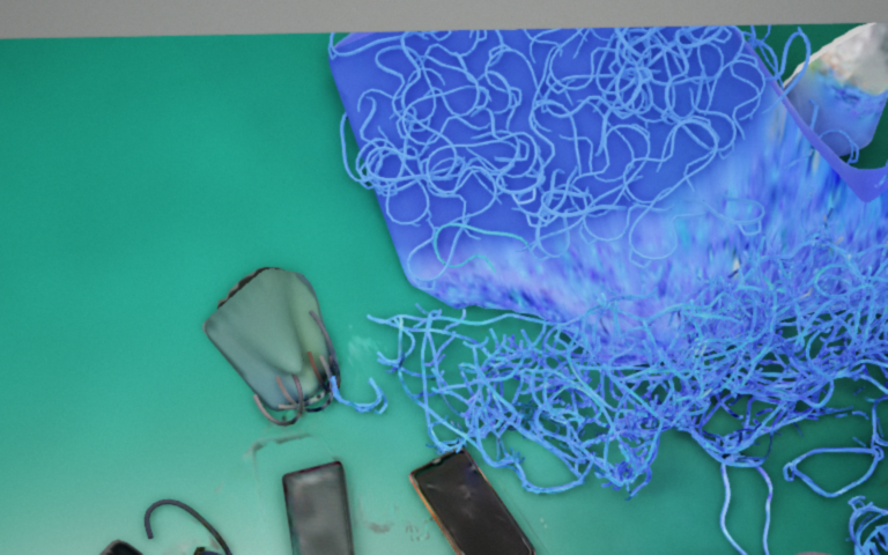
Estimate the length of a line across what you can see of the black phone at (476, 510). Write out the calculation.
Physical size ≈ 8.1 cm
Edges: (443, 534), (498, 496)
Apparent size = √((498 − 443)² + (534 − 496)²) = 67 px
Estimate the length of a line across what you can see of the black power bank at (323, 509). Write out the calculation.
Physical size ≈ 7.1 cm
Edges: (286, 514), (348, 507)
Apparent size = √((348 − 286)² + (514 − 507)²) = 62 px
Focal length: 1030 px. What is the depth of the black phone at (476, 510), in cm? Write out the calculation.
Distance = focal length × physical size / apparent size = 1030 × 8.1 / 67 = 124.5 cm
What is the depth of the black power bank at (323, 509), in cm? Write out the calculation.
Distance = focal length × physical size / apparent size = 1030 × 7.1 / 62 = 118.0 cm
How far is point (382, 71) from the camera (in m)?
1.403
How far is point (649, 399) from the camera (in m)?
1.279
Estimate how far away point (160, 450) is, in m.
1.220
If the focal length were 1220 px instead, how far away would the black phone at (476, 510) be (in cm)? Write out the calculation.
Distance = focal length × physical size / apparent size = 1220 × 8.1 / 67 = 147.5 cm
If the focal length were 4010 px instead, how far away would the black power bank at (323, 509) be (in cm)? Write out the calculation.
Distance = focal length × physical size / apparent size = 4010 × 7.1 / 62 = 459.2 cm
